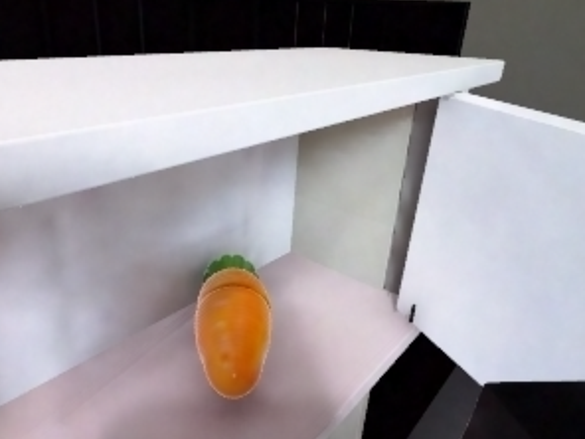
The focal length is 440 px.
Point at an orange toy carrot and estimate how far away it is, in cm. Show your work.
Position in the image: (234, 313)
Endpoints: (196, 326), (270, 326)
Span in pixels = 270 - 196 = 74 px
Real span ~ 3.3 cm
Depth = focal length * real span / span in pixels = 440 * 3.3 / 74 = 19.6 cm
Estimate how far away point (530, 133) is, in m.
0.165
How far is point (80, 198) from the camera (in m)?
0.185
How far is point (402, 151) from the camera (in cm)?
24.1
